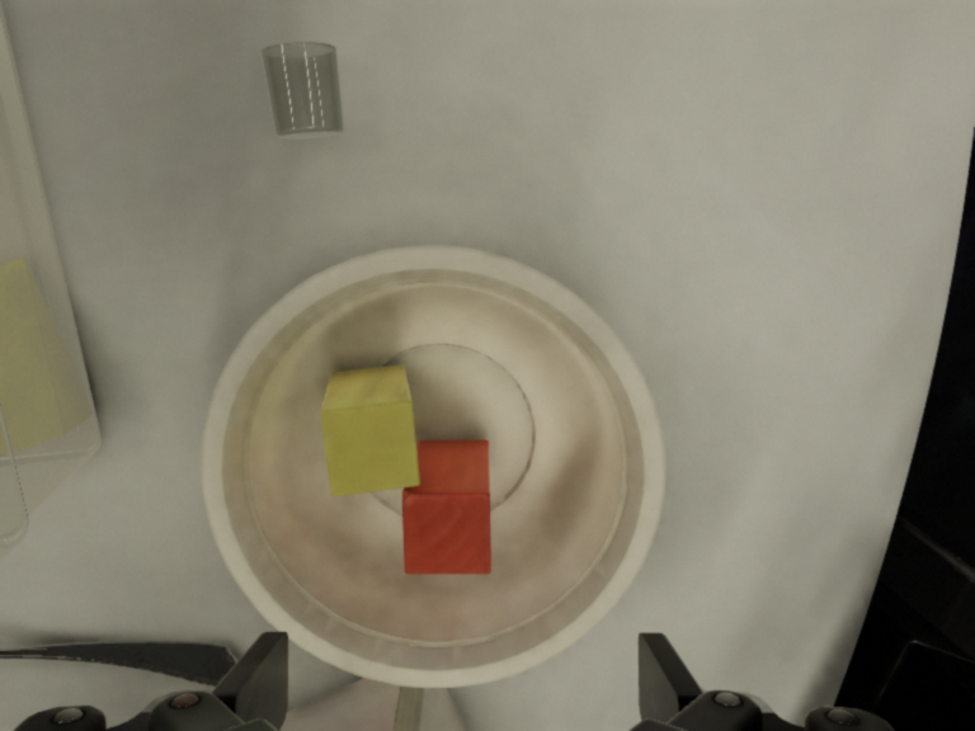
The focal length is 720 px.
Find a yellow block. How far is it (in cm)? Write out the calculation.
Position in the image: (375, 421)
Edges: (323, 435), (413, 424)
Size in the image = √((413 − 323)² + (435 − 424)²) = 91 px
True size ≈ 2.8 cm
Depth = focal length × true size ÷ size in the image = 720 × 2.8 ÷ 91 = 22.2 cm
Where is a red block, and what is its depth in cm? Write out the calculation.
Position in the image: (461, 493)
Edges: (402, 506), (489, 506)
Size in the image = 489 − 402 = 87 px
True size ≈ 2.8 cm
Depth = focal length × true size ÷ size in the image = 720 × 2.8 ÷ 87 = 23.2 cm
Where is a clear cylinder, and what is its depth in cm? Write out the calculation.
Position in the image: (296, 108)
Edges: (297, 42), (308, 138)
Size in the image = √((308 − 297)² + (138 − 42)²) = 97 px
True size ≈ 3.2 cm
Depth = focal length × true size ÷ size in the image = 720 × 3.2 ÷ 97 = 23.8 cm
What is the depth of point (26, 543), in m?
0.306
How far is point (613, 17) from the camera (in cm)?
26.8
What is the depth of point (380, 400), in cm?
22.9
